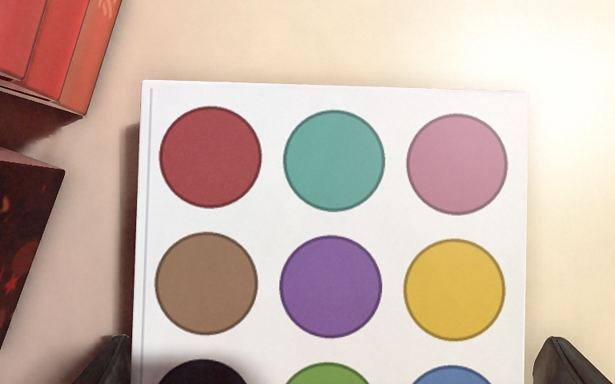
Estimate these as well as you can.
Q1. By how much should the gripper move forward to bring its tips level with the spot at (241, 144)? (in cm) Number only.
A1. 2.7

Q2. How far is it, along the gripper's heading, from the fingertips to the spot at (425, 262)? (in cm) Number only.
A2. 1.0

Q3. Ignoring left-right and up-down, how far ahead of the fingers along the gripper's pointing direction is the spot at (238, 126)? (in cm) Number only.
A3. 3.0

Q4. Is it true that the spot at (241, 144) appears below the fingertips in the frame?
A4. no

